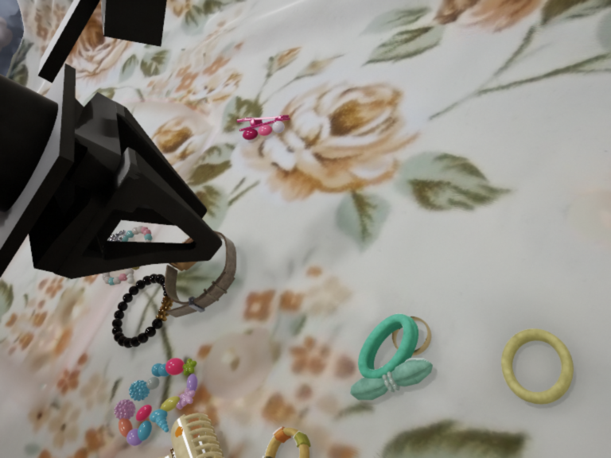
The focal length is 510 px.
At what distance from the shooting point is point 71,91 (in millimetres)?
246

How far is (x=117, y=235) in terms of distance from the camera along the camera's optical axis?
484 millimetres

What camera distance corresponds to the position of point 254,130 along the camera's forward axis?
17.78 inches

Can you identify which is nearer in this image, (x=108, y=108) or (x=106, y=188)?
(x=106, y=188)

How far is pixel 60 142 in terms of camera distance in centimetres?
20.1

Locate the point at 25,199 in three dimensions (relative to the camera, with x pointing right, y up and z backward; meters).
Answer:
(-0.114, 0.012, -0.207)

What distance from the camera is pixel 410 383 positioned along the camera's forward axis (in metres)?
0.251

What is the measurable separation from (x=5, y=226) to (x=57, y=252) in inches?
0.92

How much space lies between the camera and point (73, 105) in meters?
0.235

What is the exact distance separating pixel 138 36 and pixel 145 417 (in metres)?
0.239

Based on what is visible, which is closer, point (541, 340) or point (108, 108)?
point (541, 340)

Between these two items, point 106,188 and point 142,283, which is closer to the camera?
point 106,188

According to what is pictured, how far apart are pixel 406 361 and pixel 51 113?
7.93 inches

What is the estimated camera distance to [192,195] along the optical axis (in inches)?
11.86

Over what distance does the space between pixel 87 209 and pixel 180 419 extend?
140 millimetres

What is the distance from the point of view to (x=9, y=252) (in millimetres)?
209

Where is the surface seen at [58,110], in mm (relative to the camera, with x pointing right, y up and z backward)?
(-111, 53, -229)
